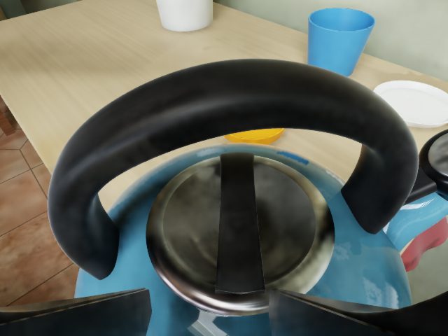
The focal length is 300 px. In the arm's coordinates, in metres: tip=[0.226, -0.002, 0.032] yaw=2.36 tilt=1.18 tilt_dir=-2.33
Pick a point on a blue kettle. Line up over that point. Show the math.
Blue kettle: pixel (365, 240)
Going straight down, the gripper lands at: (213, 317)
Error right in the image ≈ 0.075 m
Error up in the image ≈ 0.038 m
Image right, in the arm's axes = (cos(yaw), sin(yaw)) = (cos(2.36), sin(2.36)) = (-0.710, 0.704)
Image up, in the arm's axes = (-sin(yaw), cos(yaw)) = (-0.704, -0.710)
Move = error right × image right + error up × image up = 0.075 × (-0.710, 0.704) + 0.038 × (-0.704, -0.710) = (-0.080, 0.026) m
Target = tip + move = (0.226, -0.002) + (-0.080, 0.026) = (0.146, 0.024) m
Distance to move = √((-0.080)² + 0.026²) = 0.084 m
Lined up before the move (within 0.02 m)? 0.084 ≥ 0.02, so no
